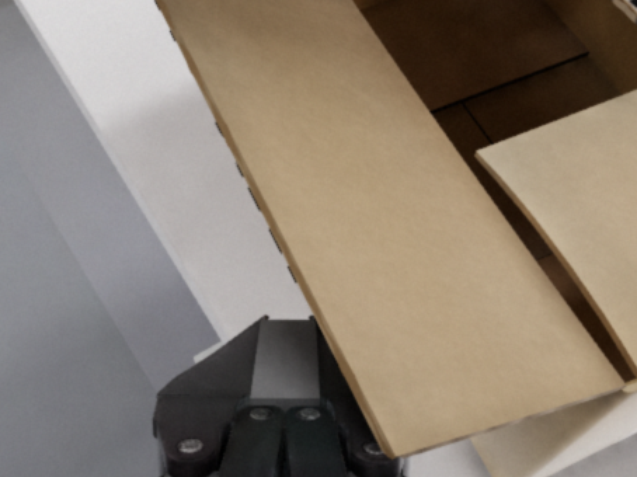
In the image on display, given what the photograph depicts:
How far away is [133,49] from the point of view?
34.3cm

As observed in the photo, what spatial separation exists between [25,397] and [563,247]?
3.477ft

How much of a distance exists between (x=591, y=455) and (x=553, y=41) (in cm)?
18.4

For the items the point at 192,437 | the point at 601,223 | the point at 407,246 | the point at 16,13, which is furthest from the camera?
the point at 16,13

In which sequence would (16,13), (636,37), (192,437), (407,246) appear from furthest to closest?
(16,13) → (636,37) → (407,246) → (192,437)

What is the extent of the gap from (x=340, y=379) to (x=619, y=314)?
0.218 feet

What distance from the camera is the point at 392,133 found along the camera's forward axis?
0.577 ft

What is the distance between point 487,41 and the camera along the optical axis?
340mm

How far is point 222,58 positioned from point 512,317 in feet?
0.26

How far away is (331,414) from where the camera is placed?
12.6 centimetres

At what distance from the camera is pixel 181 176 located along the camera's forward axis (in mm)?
307

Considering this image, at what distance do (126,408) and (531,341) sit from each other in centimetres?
100.7

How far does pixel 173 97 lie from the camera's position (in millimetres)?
328

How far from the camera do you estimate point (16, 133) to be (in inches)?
52.49

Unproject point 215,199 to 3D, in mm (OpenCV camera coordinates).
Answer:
(-42, -15, 301)

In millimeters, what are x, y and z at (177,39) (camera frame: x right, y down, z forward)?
(-29, -41, 155)

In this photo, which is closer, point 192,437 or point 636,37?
point 192,437

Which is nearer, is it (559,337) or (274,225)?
(274,225)

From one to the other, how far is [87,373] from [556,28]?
931mm

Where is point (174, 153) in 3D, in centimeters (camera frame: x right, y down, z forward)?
(-6.0, -3.5, 31.3)

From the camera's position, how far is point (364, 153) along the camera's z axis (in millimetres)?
163

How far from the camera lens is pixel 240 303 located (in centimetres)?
27.8

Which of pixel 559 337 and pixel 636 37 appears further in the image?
pixel 636 37
